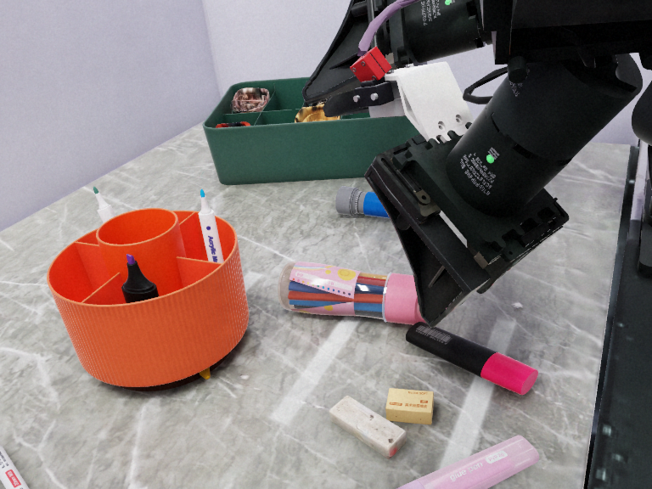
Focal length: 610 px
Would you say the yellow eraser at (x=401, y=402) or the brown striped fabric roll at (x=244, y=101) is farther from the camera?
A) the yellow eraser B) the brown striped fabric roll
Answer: B
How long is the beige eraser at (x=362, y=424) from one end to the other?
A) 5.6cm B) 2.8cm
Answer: A
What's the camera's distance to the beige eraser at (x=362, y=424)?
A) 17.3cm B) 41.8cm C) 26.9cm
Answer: B
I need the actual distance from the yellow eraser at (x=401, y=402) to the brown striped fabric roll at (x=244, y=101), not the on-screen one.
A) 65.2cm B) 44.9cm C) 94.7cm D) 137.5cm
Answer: A
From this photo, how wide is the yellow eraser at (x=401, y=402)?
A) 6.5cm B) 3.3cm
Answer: B
